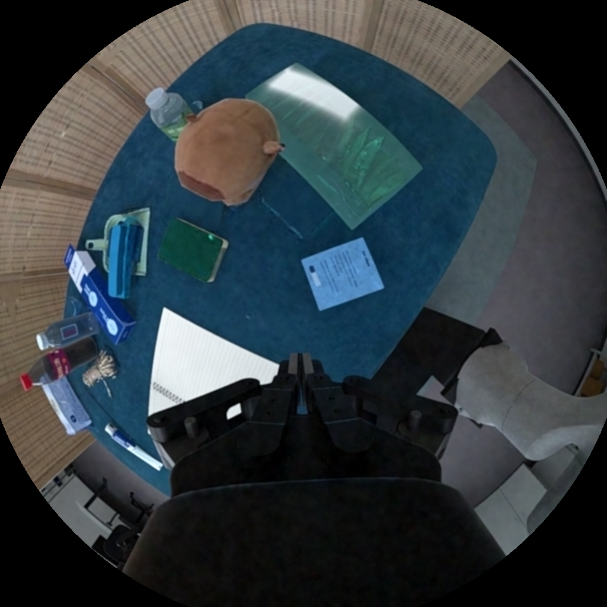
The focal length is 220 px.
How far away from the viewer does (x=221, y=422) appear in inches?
3.28

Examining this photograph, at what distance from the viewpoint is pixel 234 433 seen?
2.61 inches

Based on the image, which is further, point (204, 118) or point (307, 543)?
point (204, 118)

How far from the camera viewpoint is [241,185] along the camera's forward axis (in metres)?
0.22

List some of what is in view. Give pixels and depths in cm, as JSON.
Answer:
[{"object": "toothpaste box", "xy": [78, 270], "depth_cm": 31.7}, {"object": "brown plush toy", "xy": [236, 139], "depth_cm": 17.7}, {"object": "translucent green box", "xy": [319, 146], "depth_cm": 22.2}, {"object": "small light blue box", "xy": [345, 274], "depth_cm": 28.3}, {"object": "bright blue block", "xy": [115, 283], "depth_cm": 29.6}]

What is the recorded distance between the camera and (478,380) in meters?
0.30

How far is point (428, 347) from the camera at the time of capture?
485 mm

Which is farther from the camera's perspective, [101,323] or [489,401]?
[101,323]

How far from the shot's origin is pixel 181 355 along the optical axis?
1.208 ft

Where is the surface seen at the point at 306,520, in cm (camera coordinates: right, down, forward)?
(0.0, 2.4, 1.7)

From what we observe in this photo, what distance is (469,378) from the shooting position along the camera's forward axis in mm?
320

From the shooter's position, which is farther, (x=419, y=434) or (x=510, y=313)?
(x=510, y=313)

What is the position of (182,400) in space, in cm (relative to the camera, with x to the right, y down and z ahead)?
(-25.1, 20.0, 38.5)

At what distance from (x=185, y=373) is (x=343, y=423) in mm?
405

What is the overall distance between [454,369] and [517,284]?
137.7 centimetres

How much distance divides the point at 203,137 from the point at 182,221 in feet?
0.56

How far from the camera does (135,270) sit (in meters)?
0.35
